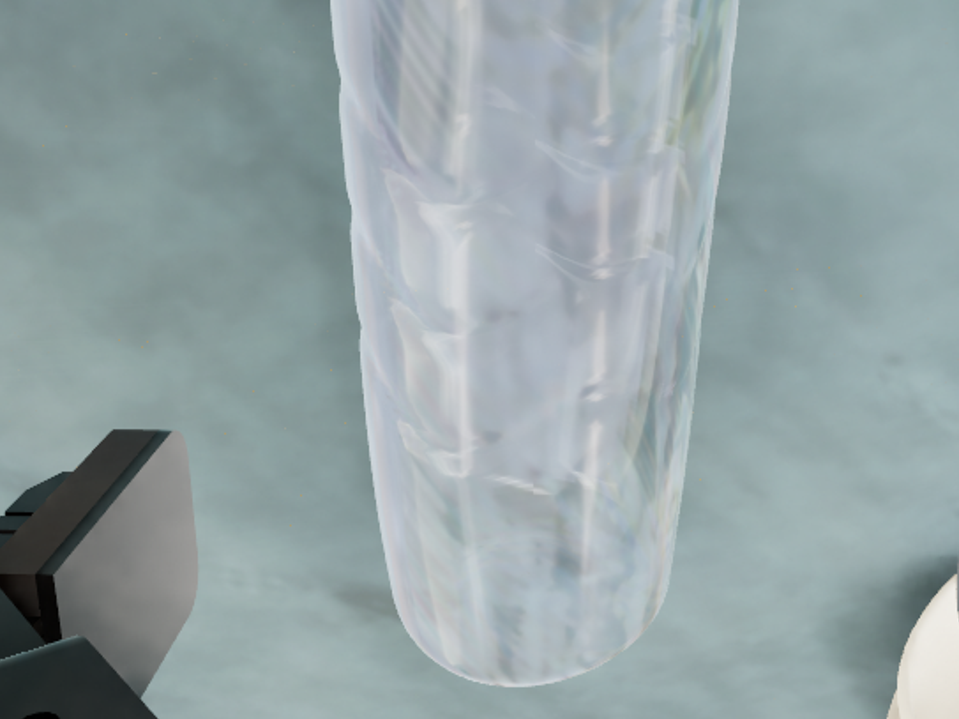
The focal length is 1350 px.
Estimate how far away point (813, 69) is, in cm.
22.3
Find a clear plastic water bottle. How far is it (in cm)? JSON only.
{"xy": [488, 59], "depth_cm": 16.4}
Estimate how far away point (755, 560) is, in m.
0.299
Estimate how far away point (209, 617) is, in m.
0.319
